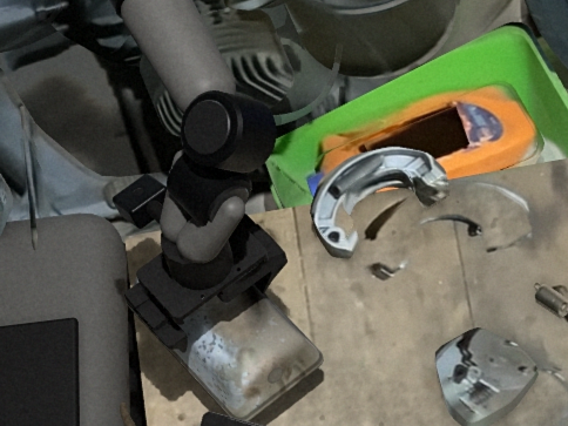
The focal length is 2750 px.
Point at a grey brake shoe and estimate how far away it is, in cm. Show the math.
Location: (367, 181)
Opposite edges: (315, 229), (430, 155)
Apparent span = sqrt((430 - 315)^2 + (229 - 155)^2) = 137 px
Real span ≈ 13.2 cm
Distance = focal length * real span / apparent span = 2750 * 13.2 / 137 = 265.0 cm
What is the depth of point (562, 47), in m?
2.886
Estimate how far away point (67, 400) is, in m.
2.590
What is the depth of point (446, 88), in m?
2.901
